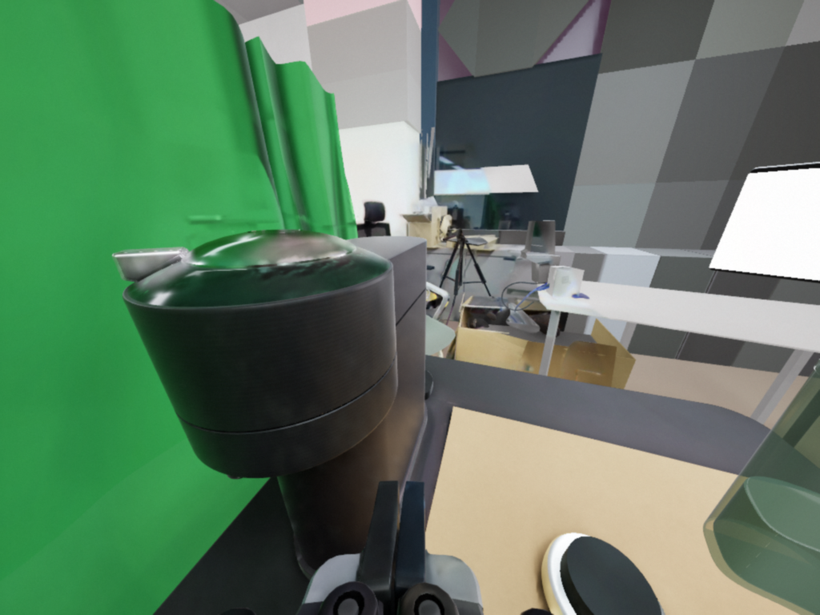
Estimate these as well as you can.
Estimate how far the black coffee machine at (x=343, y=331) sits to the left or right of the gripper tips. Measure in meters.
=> left 0.028
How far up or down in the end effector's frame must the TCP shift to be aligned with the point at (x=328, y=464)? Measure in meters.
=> down 0.035
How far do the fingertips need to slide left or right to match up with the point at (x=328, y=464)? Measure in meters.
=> left 0.055
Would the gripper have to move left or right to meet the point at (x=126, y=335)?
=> left
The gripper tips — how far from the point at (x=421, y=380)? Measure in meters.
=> 0.263
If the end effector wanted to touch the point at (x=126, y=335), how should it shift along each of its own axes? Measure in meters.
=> left 0.292, up 0.056 and forward 0.163
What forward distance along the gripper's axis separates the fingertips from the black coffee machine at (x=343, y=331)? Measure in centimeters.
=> 2.2
